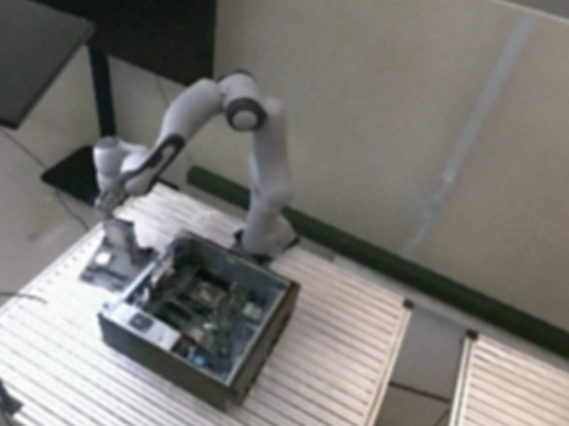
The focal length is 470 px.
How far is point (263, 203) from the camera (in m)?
1.655
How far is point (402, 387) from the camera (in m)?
2.375
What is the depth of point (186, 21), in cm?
204.8
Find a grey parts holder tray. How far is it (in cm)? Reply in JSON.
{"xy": [116, 263], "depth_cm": 170.0}
